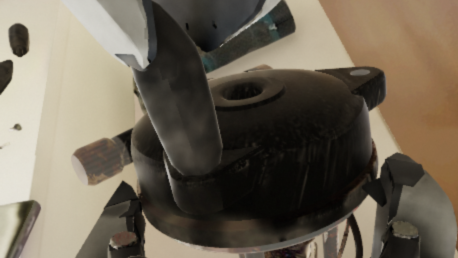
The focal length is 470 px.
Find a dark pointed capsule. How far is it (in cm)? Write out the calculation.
Position in the image: (172, 69)
Opposite edges: (143, 101), (206, 76)
Size in pixels = √((206 − 143)² + (101 − 76)²) = 68 px
Real size ≈ 1.7 cm
Distance from the camera = focal length × real size ÷ size in pixels = 470 × 1.7 ÷ 68 = 11.8 cm
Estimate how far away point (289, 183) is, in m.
0.146
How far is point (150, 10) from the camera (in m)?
0.102
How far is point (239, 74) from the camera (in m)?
0.208
